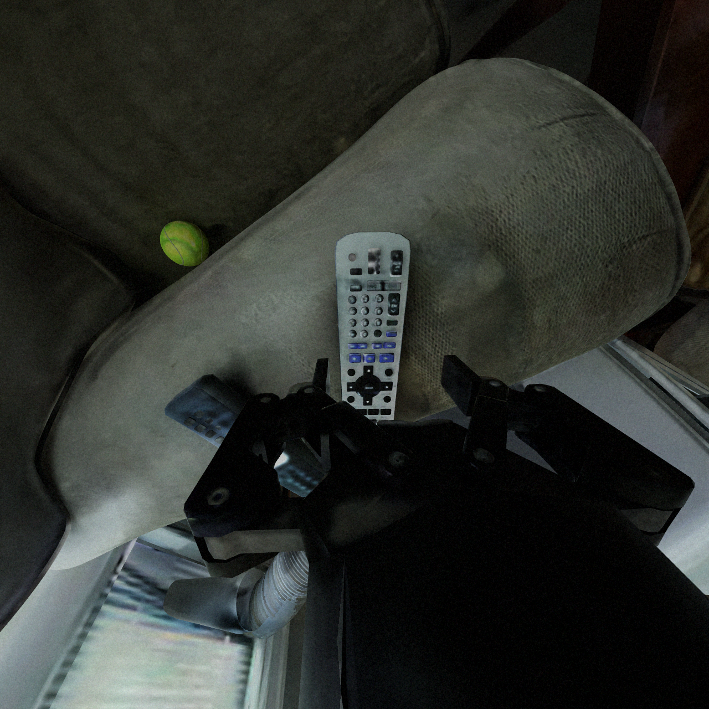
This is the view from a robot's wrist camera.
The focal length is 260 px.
Operator: gripper axis vs the silver remote seen at (x=365, y=312): inside 0.7 inches? Return a boolean.
Robot: false
Operator: How far ahead of your fingertips is the silver remote seen at (x=365, y=312), counting only the way the gripper faces?
Robot: 0.9 inches
Operator: Q: lateral offset of the tennis ball seen at (x=174, y=234) from the end effector's fingertips.
Robot: left by 10.0 inches
Operator: How do I get my jaws over to the spot at (x=35, y=531)? Need all three directions.
Robot: left by 14.6 inches / down by 8.5 inches / forward by 2.0 inches
Operator: How should I move — left/right, up/down — so the gripper aims at the spot at (x=659, y=386)?
Robot: right by 12.9 inches / down by 2.8 inches
Operator: For the fingers to point straight at the spot at (x=401, y=326), how much horizontal and vertical travel is needed?
Robot: right by 0.6 inches / up by 0.8 inches
